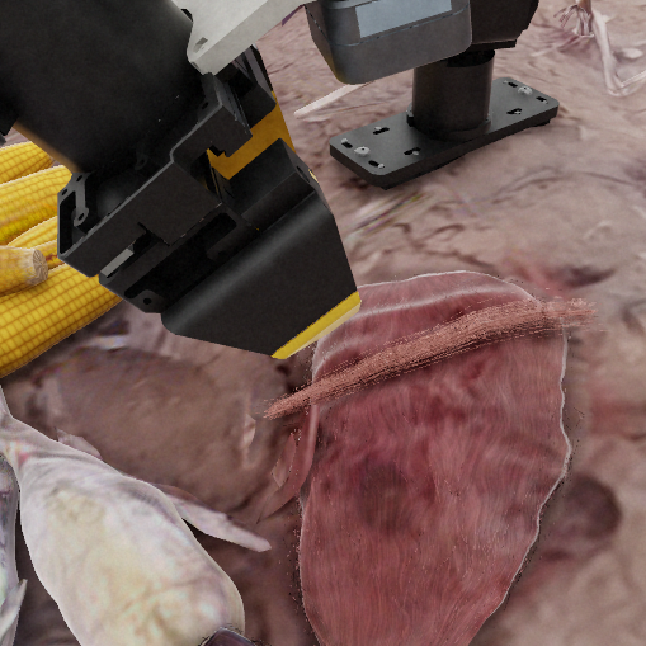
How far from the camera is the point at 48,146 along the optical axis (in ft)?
0.66

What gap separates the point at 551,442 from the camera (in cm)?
31.5

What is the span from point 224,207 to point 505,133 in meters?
0.43

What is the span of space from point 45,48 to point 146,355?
342mm

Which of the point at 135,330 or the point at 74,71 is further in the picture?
the point at 135,330

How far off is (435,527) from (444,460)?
29 mm

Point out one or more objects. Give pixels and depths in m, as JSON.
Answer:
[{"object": "yellowish corn ear", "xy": [118, 542], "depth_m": 0.312}]

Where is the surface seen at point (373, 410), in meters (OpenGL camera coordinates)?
(0.024, -0.041, -0.329)

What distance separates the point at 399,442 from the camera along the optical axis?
31.8 centimetres

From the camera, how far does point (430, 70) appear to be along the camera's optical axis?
1.717 feet

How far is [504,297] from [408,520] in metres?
0.14

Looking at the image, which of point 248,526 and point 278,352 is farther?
point 248,526

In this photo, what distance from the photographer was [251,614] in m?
0.33

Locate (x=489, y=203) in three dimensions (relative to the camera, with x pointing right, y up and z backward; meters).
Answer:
(0.123, 0.088, -0.513)

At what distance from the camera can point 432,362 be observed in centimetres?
34.2

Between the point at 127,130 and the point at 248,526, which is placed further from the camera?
the point at 248,526

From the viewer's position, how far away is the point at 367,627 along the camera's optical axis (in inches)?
11.83

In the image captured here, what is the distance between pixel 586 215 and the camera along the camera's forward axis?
0.48m
